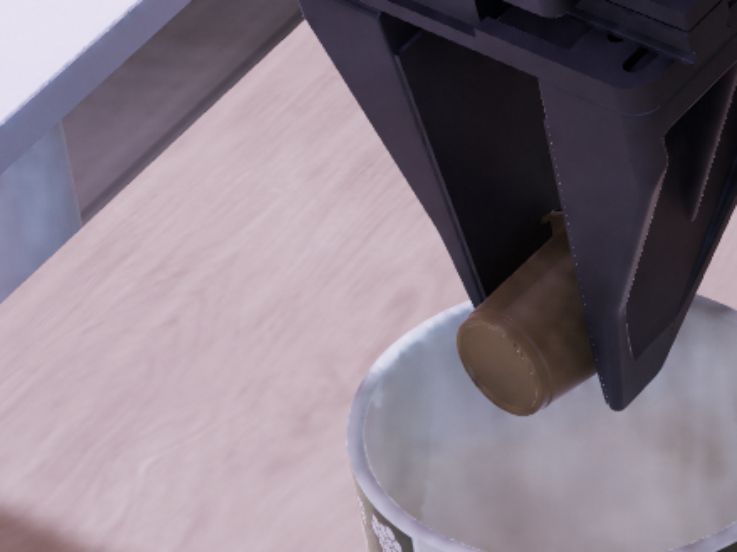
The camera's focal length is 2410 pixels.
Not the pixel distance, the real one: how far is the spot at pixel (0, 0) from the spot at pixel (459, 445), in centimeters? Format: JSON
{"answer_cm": 32.9}
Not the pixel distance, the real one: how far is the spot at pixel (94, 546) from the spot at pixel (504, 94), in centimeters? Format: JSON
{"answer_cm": 17.1}
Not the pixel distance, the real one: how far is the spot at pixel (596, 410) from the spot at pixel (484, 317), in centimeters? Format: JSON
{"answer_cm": 6.8}
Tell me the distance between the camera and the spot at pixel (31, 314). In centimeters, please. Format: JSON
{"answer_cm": 59.6}
